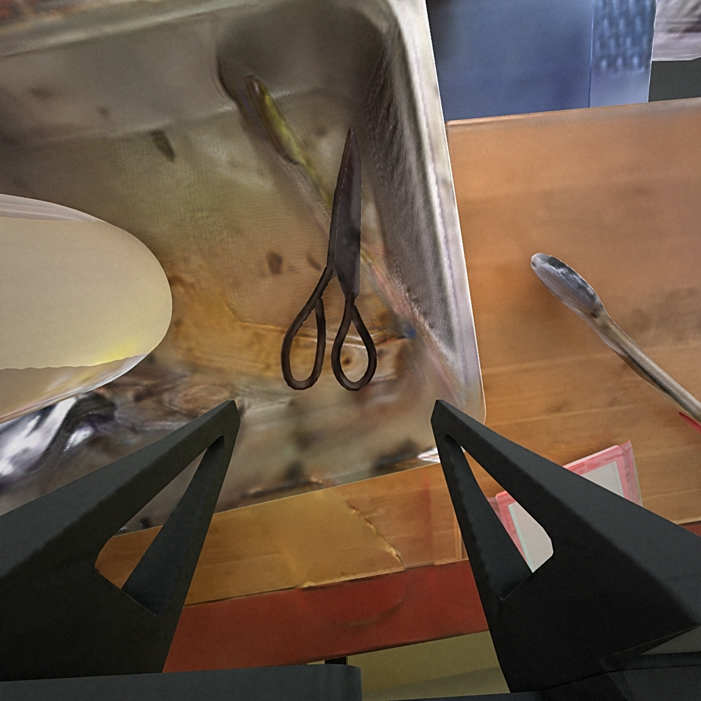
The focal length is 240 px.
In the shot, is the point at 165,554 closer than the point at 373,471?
Yes

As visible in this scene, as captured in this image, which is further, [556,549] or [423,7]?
[423,7]

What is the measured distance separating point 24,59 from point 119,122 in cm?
3.9

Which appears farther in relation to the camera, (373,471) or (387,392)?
(387,392)

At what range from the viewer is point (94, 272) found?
130 millimetres

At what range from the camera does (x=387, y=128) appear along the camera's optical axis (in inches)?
6.04

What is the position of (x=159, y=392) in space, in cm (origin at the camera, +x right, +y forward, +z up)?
(-16.0, 19.7, -3.5)

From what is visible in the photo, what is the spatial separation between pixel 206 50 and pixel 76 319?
0.17 m

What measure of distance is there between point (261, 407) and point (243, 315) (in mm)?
79

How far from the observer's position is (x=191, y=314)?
0.19m

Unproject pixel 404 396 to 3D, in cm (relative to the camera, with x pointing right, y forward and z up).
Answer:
(4.7, 20.7, -4.1)

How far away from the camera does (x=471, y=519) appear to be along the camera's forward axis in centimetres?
8.2

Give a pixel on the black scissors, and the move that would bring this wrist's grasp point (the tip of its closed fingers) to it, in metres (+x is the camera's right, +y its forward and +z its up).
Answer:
(348, 251), offset (0.004, 0.071, 0.102)

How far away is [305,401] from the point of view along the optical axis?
20.6 cm

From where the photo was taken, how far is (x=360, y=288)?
0.629ft

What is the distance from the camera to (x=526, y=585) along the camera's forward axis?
5.8cm

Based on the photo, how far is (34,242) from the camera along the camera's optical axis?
0.11m

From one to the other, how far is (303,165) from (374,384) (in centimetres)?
17.9
